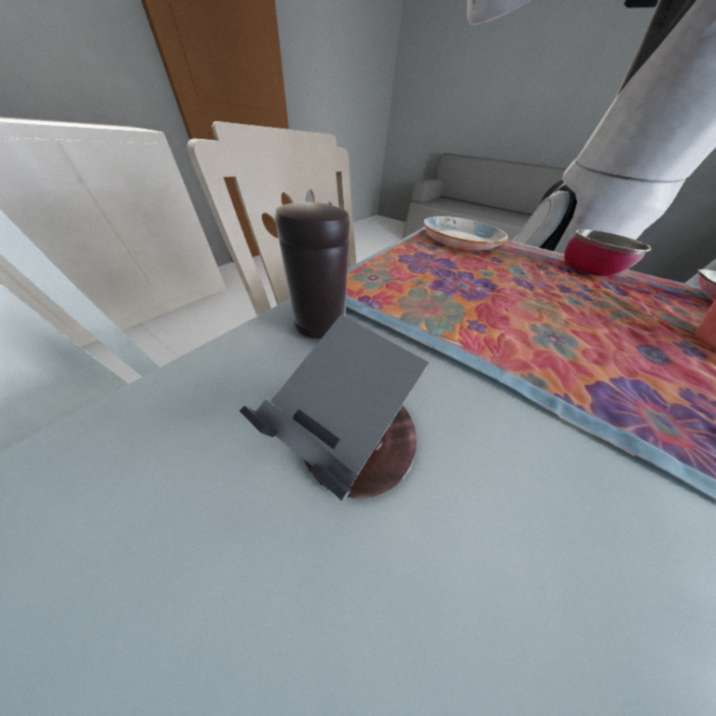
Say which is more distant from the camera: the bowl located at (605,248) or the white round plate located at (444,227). the white round plate
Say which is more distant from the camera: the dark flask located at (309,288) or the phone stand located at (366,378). the dark flask
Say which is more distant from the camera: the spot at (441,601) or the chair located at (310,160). the chair located at (310,160)
